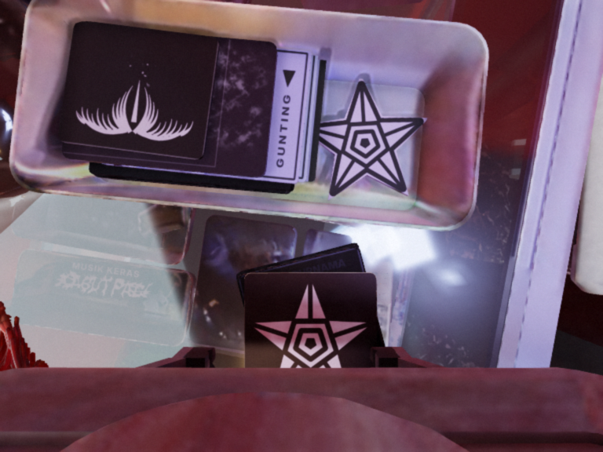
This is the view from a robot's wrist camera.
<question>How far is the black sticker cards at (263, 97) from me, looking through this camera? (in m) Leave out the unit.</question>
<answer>0.154</answer>
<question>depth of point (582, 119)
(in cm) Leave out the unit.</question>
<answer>17.8</answer>
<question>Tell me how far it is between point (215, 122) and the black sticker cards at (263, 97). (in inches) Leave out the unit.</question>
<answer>1.0</answer>
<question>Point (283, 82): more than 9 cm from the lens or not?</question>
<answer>yes</answer>
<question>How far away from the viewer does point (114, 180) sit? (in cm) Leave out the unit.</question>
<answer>17.8</answer>
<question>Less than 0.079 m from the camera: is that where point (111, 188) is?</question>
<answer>no</answer>
